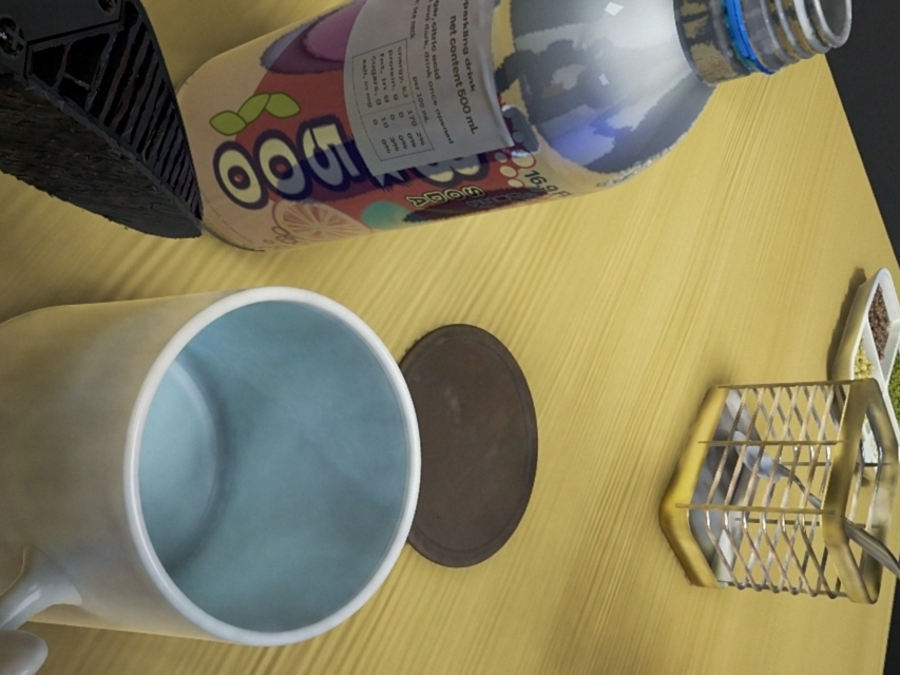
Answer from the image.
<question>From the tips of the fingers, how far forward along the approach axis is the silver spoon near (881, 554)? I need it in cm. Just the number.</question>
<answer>25.5</answer>
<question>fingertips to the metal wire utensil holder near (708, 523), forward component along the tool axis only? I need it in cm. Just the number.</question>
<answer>31.5</answer>
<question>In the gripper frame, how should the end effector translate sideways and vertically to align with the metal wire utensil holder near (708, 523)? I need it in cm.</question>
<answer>right by 13.4, down by 2.9</answer>
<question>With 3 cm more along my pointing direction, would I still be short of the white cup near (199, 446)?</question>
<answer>Yes.</answer>
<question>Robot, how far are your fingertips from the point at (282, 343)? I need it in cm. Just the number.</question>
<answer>4.5</answer>
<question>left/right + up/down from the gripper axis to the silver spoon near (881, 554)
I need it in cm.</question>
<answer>right by 20.7, down by 3.9</answer>
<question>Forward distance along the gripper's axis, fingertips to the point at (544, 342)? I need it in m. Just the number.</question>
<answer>0.234</answer>
